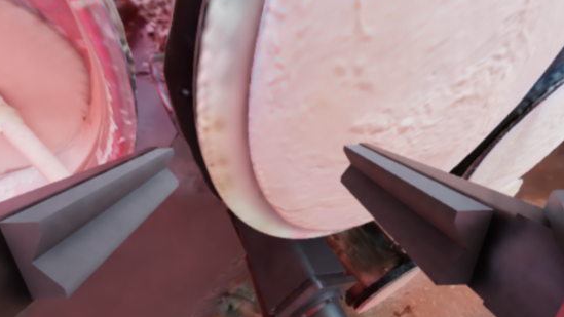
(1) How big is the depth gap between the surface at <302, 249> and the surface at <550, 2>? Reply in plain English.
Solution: By about 28.5 centimeters.
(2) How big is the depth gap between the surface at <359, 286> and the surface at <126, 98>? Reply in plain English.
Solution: By about 76.3 centimeters.
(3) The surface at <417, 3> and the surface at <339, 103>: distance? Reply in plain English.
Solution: Looks like 6.7 centimeters.
